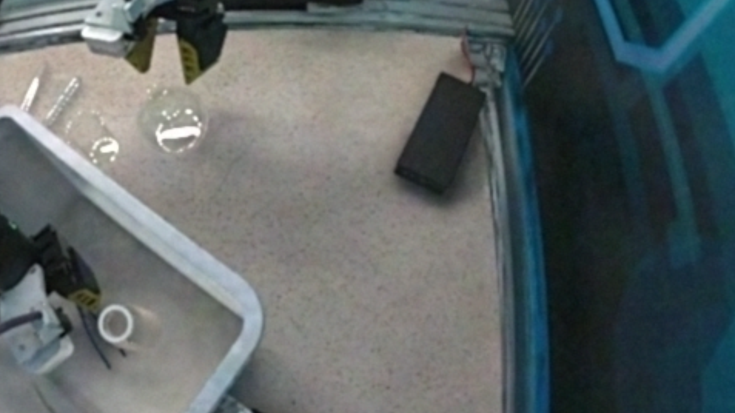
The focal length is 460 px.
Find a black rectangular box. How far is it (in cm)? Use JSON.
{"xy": [418, 165], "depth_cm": 48.4}
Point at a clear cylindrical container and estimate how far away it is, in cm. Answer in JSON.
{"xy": [140, 335], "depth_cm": 40.5}
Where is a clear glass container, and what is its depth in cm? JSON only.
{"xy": [182, 122], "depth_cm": 47.6}
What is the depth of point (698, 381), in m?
0.23
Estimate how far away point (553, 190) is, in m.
0.47
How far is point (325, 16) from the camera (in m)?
0.58
